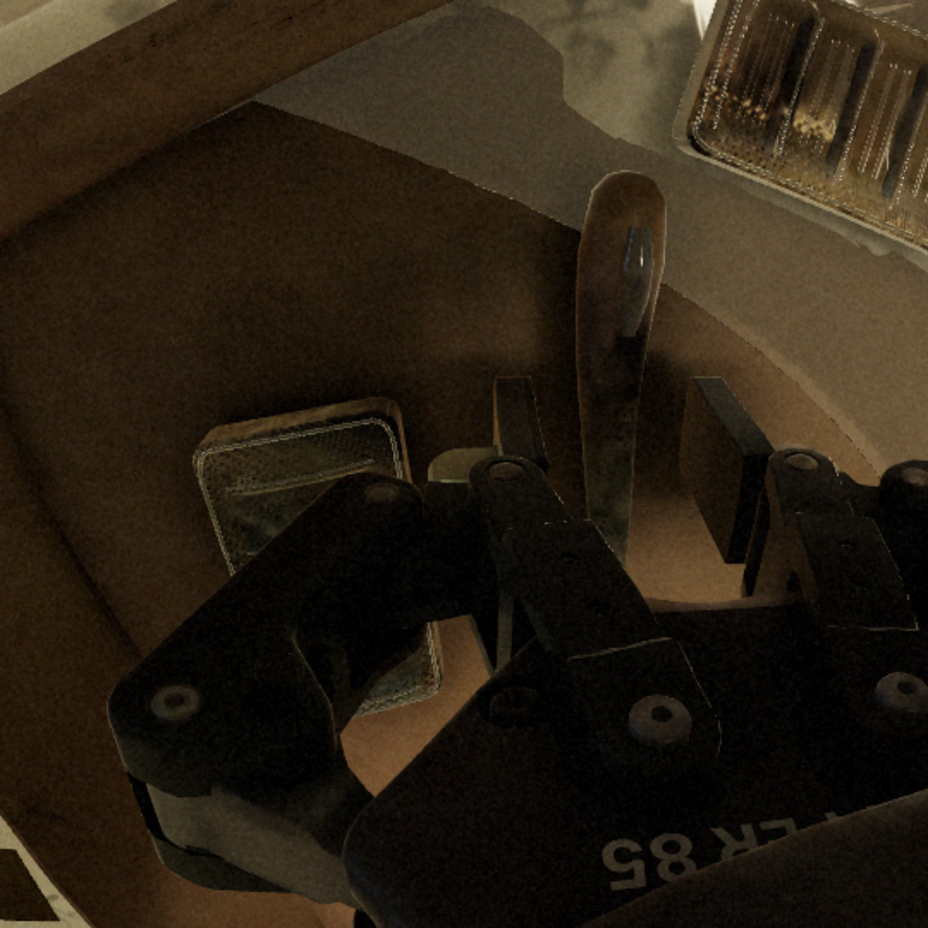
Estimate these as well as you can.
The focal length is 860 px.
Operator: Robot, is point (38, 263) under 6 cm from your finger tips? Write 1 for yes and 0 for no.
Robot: 0
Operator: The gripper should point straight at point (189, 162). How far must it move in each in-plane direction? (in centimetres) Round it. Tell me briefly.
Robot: Roughly 9 cm left and 5 cm up.
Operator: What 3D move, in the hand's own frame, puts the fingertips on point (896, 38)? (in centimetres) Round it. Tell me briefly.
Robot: It's 6 cm right, 8 cm up and 1 cm forward.
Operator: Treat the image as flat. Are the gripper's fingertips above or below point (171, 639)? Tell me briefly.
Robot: In the image, the gripper's fingertips are above point (171, 639).
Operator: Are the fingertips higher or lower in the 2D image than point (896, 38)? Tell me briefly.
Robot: The fingertips are lower in the 2D image.
